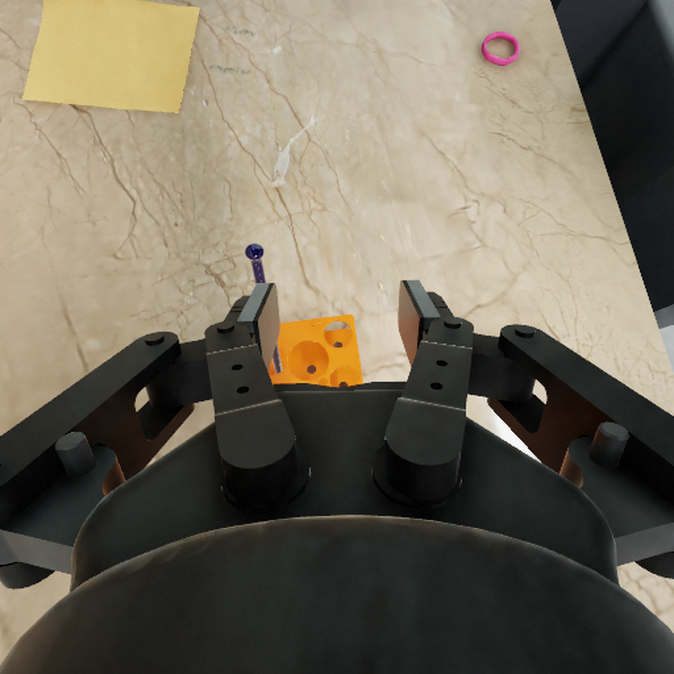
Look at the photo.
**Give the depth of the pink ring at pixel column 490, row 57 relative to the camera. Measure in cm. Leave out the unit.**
42.0

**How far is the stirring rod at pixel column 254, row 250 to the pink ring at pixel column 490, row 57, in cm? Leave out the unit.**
39.1

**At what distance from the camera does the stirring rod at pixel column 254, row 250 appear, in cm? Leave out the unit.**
20.6

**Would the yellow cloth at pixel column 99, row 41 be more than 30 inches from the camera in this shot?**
nope

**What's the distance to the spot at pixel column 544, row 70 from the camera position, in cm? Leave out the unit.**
42.5

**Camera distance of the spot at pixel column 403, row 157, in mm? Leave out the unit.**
399

